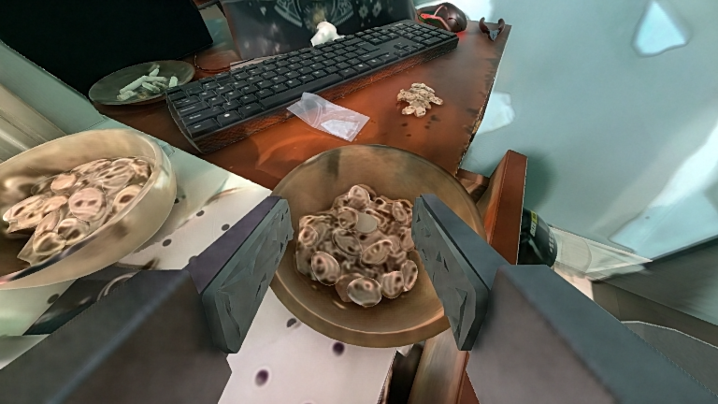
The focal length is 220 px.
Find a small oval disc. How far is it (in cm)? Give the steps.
Position in the image: (409, 268)
Edge pixels: (410, 259), (410, 288)
Span in pixels = 288 - 259 = 29 px
Real span ≈ 1.4 cm
Distance from the camera = focal length × real span / span in pixels = 220 × 1.4 / 29 = 10.6 cm
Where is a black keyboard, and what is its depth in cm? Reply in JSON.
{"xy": [361, 61], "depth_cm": 30.7}
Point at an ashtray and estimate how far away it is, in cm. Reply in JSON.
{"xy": [179, 70], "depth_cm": 32.0}
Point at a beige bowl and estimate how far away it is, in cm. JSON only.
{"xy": [112, 144], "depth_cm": 14.5}
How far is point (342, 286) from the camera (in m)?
0.100
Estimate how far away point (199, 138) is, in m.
0.209
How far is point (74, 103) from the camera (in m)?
0.189
